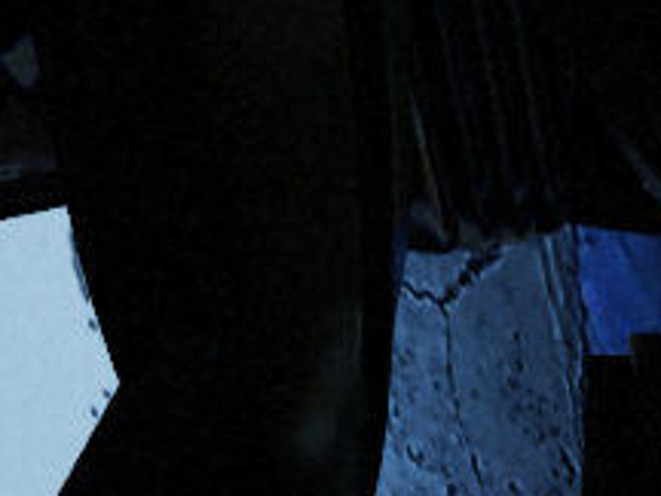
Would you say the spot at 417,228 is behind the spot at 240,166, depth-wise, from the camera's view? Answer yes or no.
Yes
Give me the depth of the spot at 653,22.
301 mm
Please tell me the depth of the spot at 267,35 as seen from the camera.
214 mm
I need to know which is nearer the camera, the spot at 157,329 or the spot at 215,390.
The spot at 215,390
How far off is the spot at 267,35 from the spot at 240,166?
26 mm
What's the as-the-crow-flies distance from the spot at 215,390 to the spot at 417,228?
248 mm
